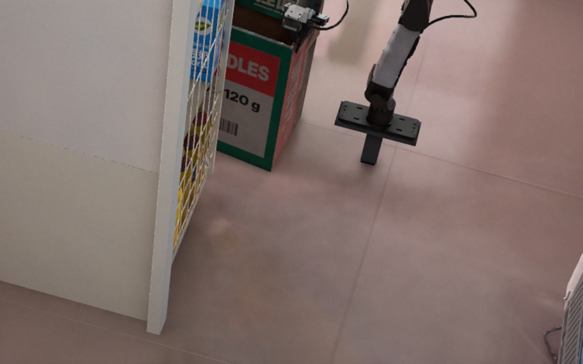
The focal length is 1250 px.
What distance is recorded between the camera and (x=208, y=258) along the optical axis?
2940 millimetres

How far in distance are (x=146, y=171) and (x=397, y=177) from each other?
3.090ft

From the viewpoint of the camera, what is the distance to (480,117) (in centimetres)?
340.3

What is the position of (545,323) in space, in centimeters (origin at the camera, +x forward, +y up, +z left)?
(294.1, -33.4, -59.9)

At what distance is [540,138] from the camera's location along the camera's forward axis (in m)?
3.376

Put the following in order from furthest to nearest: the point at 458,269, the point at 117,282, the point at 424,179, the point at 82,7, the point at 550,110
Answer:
the point at 550,110 > the point at 424,179 > the point at 458,269 > the point at 117,282 > the point at 82,7

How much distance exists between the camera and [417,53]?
11.648 feet

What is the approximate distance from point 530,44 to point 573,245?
76.7 centimetres

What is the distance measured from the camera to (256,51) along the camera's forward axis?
2906 mm

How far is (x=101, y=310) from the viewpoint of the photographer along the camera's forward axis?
2.797m

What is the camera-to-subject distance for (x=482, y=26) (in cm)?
367.4

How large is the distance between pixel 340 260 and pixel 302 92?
0.478m

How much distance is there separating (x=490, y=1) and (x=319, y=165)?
3.021 ft

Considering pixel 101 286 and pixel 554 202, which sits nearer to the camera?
pixel 101 286

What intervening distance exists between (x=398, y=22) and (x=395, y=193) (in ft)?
1.635

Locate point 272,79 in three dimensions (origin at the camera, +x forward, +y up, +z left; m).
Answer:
(2.947, 0.243, 0.046)

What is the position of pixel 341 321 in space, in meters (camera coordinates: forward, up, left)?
(2.865, -0.322, -0.116)

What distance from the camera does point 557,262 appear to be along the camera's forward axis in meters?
3.079

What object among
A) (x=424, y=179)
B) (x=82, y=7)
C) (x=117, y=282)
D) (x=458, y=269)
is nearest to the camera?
(x=82, y=7)

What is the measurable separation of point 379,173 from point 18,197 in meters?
1.004

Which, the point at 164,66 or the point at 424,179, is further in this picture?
the point at 424,179

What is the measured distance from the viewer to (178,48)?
2.162 m

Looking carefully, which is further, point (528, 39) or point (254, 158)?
point (528, 39)
